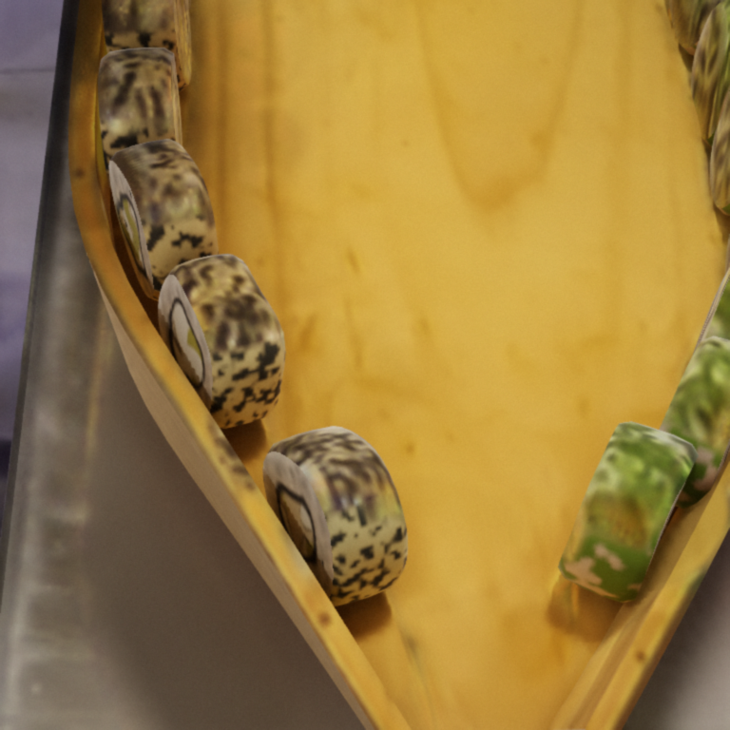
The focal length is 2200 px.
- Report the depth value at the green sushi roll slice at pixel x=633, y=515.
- About 528 millimeters.
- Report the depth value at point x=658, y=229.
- About 645 millimeters.
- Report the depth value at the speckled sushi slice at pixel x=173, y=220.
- About 584 millimeters.
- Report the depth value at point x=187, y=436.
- About 563 millimeters.
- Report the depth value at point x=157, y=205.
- About 583 millimeters.
